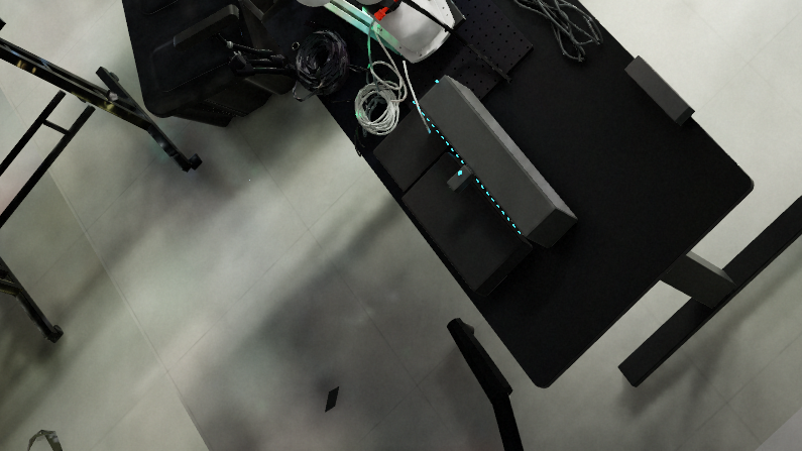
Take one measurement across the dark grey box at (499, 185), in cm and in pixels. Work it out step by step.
Real size ≈ 43.1 cm
Edge pixels: (424, 95), (550, 247)
Apparent size = sqrt((550 - 424)^2 + (247 - 95)^2) = 197 px
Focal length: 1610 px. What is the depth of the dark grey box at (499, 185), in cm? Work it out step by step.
Depth = focal length * real size / apparent size = 1610 * 43.1 / 197 = 352.2 cm
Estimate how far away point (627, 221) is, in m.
3.27
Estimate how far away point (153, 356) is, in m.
4.76
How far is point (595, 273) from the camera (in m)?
3.27
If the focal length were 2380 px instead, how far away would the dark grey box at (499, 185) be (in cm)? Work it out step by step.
Depth = focal length * real size / apparent size = 2380 * 43.1 / 197 = 520.7 cm
